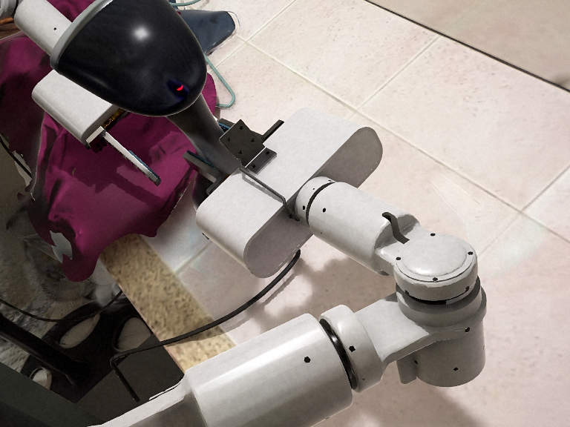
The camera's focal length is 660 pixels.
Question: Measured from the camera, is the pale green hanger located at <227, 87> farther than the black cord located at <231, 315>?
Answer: yes

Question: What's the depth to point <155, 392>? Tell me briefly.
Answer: Approximately 143.6 cm.

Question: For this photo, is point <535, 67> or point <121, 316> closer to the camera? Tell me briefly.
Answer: Point <535, 67>, by the look of it.

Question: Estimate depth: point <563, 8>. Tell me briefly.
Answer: Maybe 67.4 cm.

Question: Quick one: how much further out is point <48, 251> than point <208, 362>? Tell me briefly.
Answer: About 141.2 cm further away.

